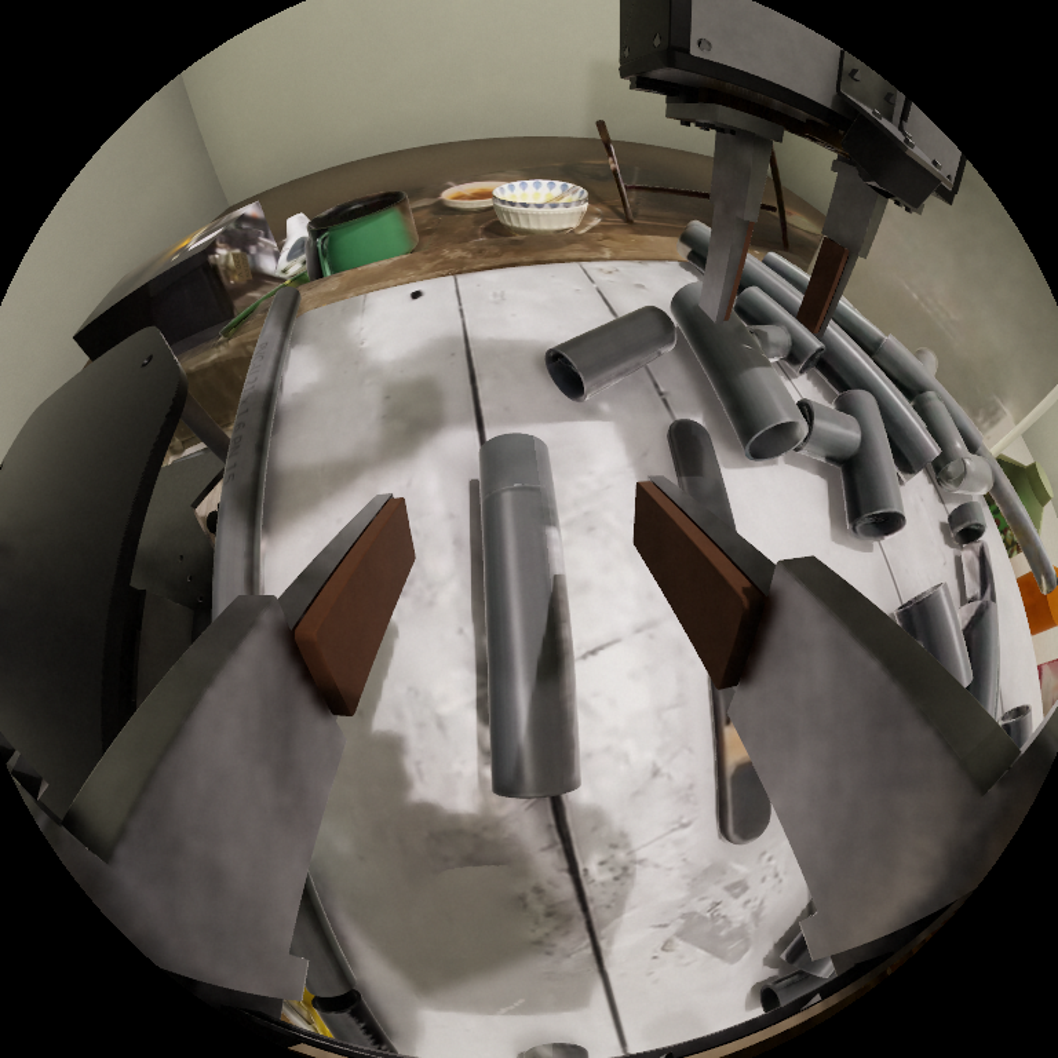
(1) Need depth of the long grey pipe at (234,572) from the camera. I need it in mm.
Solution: 123 mm.
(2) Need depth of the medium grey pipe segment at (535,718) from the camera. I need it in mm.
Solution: 98 mm.
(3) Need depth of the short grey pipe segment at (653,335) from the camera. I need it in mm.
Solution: 167 mm.
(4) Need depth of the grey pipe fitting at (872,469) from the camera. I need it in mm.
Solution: 132 mm.
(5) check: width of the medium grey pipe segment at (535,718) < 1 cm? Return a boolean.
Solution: False
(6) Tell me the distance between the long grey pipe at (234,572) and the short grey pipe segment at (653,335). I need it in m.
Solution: 0.209 m.
